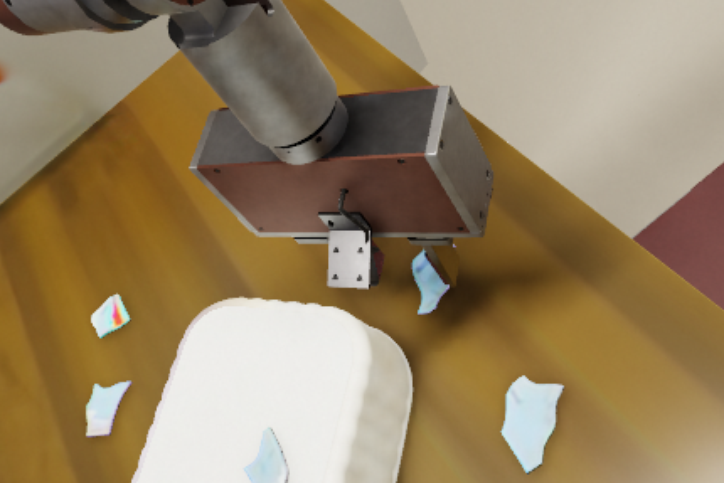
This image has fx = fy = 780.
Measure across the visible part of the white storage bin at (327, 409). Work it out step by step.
Physical span ≈ 16.9 cm
Edge pixels: (163, 391), (412, 391)
Span in pixels = 412 − 163 = 249 px
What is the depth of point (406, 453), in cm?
50.5
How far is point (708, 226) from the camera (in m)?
0.914
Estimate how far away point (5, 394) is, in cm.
71.4
